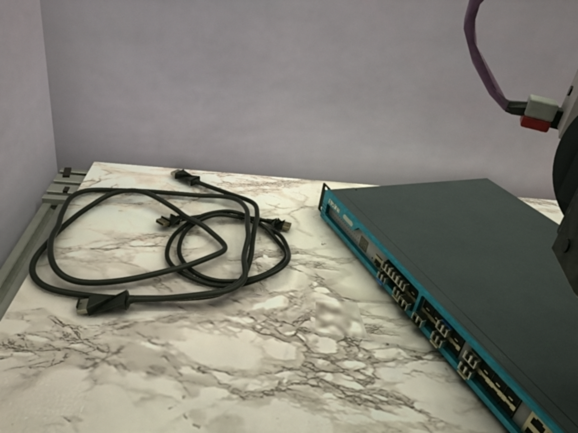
Which of the spot at pixel (307, 377) and the spot at pixel (30, 86) is at the greater distance from the camera?
A) the spot at pixel (30, 86)
B) the spot at pixel (307, 377)
A) the spot at pixel (30, 86)
In three-dimensional space, how far apart are the spot at pixel (513, 108) and the long tangled black cable at pixel (124, 298)?
A) 53.7 cm
B) 35.4 cm
B) 35.4 cm
I want the one farther from the camera, the long tangled black cable at pixel (124, 298) or the spot at pixel (272, 240).
A) the long tangled black cable at pixel (124, 298)
B) the spot at pixel (272, 240)
B) the spot at pixel (272, 240)
Depth to the spot at pixel (454, 0), please.
A) 36.6 cm
B) 20.9 cm
C) 64.0 cm
C) 64.0 cm
Of the spot at pixel (317, 310) and the spot at pixel (130, 37), which one is farther from the camera?
A) the spot at pixel (317, 310)
B) the spot at pixel (130, 37)
B) the spot at pixel (130, 37)
What distance is the spot at pixel (513, 108) from the camera at?
A) 29.2 cm
B) 13.3 cm
A) 29.2 cm
What is the true 3D distance from the spot at pixel (30, 86) to the spot at pixel (130, 37)?
A) 40.5 cm
B) 8.0 cm
C) 23.6 cm
D) 13.7 cm
D) 13.7 cm
